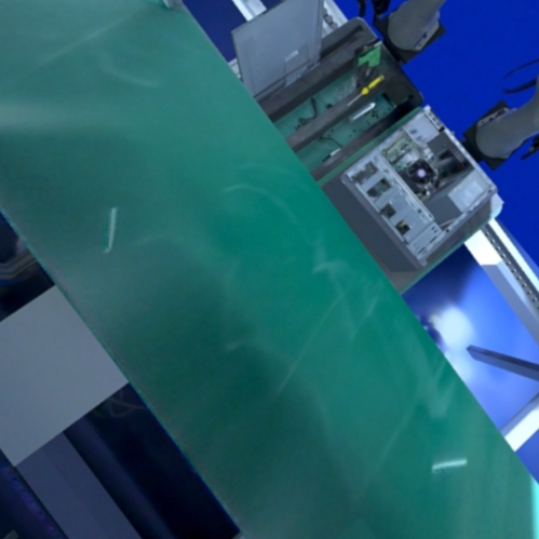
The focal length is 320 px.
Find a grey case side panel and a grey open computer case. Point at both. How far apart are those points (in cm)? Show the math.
Grey case side panel: at (268, 63), depth ~ 104.4 cm
Grey open computer case: at (389, 191), depth ~ 98.5 cm
Difference in the image plane ~ 56.2 cm
Depth difference = 104.4 - 98.5 = 5.9 cm
Distance = sqrt(difference in the image plane**2 + depth difference**2) = sqrt(56.2**2 + 5.9**2) = 56.5 cm
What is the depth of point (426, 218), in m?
0.99
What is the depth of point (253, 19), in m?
0.89
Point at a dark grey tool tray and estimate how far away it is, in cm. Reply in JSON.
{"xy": [396, 80], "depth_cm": 120.5}
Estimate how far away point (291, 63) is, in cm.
110.9
